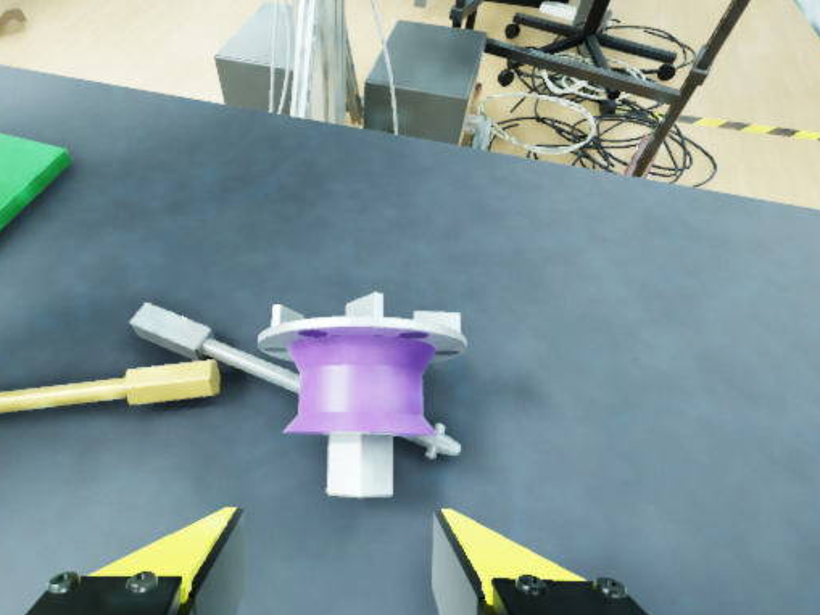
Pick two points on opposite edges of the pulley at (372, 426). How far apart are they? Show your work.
Real size ≈ 6.2 cm
Opposite edges: (356, 299), (381, 497)
Size in the image = √((381 − 356)² + (497 − 299)²) = 200 px
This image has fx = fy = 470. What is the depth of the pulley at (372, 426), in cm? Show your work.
Distance = focal length × real size ÷ size in the image = 470 × 6.2 ÷ 200 = 14.6 cm
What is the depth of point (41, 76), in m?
0.334
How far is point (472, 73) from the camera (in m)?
1.092
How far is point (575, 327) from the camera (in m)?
0.213
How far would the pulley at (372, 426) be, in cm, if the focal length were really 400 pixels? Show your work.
Distance = focal length × real size ÷ size in the image = 400 × 6.2 ÷ 200 = 12.4 cm
